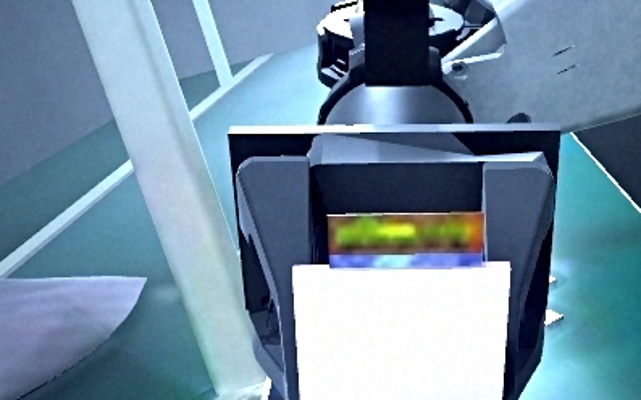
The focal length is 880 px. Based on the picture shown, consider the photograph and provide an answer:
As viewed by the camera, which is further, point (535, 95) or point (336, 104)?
point (535, 95)

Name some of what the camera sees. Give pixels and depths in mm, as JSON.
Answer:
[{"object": "rectangular panel", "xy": [370, 320], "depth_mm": 185}]

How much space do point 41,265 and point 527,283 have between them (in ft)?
3.695

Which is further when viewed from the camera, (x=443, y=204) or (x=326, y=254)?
(x=326, y=254)

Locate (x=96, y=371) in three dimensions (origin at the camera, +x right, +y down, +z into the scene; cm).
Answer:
(-19.5, 15.0, 81.1)

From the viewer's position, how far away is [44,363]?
80.7 centimetres

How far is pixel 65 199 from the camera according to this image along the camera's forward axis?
1.683 m

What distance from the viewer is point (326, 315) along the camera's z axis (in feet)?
0.606

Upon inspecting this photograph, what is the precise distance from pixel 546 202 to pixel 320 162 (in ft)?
0.212

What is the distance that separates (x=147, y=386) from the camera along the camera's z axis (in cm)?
74.4

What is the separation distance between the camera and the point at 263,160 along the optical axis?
24.7 centimetres

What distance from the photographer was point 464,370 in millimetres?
190

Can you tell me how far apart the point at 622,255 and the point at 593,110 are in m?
0.346

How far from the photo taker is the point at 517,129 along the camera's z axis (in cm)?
26.5

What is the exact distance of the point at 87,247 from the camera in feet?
4.198

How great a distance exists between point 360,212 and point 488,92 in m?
0.120

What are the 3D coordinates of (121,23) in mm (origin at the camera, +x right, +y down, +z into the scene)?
(-130, -117, 598)

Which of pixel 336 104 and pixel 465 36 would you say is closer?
pixel 336 104
